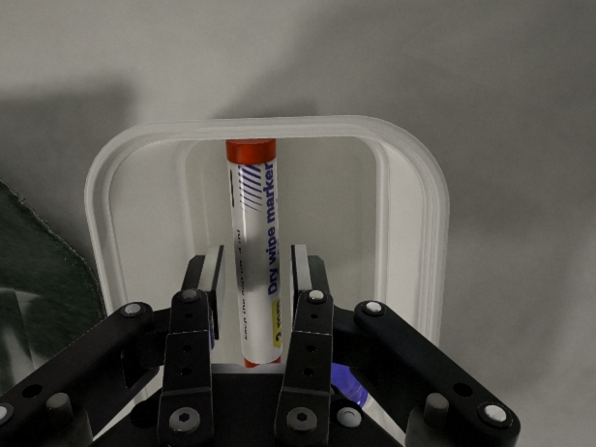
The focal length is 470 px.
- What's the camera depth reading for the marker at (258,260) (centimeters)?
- 19 cm
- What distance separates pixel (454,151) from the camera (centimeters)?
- 18 cm
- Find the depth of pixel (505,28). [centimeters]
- 16 cm
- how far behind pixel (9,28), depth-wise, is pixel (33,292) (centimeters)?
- 4 cm
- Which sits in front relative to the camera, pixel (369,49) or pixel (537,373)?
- Pixel (369,49)
